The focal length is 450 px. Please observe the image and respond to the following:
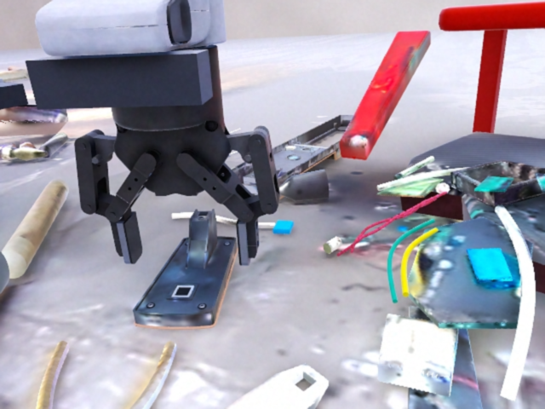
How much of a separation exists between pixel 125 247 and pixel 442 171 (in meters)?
0.295

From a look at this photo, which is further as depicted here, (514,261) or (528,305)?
(514,261)

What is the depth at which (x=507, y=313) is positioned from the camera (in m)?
0.249

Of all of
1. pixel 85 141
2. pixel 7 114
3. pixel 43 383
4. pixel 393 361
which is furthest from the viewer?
pixel 7 114

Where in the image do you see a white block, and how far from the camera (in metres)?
(416, 365), 0.232 metres

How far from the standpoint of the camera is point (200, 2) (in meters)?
0.252

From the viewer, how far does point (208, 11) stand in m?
0.260

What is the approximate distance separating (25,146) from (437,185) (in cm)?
67.1

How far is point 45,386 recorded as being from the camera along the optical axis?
0.833 ft

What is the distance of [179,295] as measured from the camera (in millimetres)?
330

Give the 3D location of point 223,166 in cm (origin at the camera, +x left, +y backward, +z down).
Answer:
(3.7, -33.6, -2.9)

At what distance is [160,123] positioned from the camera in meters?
0.276

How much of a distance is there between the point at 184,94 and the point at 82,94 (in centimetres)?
5.5

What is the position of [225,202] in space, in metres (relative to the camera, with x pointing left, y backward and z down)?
(0.034, -0.320, -0.002)

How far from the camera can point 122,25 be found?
0.679 feet

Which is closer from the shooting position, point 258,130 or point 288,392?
point 288,392

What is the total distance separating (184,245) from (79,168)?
12.0cm

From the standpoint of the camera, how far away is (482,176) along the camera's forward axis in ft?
1.349

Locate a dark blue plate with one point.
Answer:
(180, 305)

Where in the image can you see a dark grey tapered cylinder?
(313, 189)
